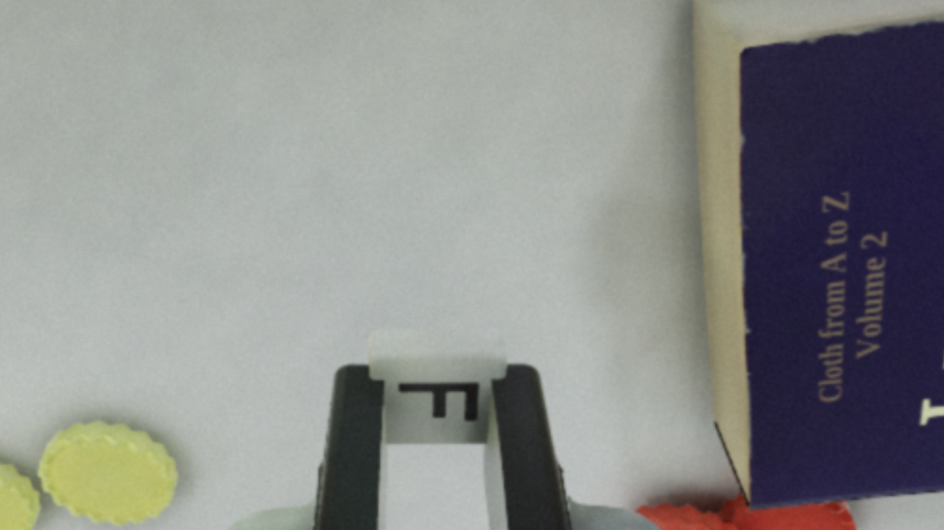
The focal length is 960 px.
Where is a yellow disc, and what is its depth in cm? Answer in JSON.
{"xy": [122, 461], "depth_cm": 22.6}
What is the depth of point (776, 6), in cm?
14.6
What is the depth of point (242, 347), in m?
0.211
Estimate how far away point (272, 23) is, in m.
0.168
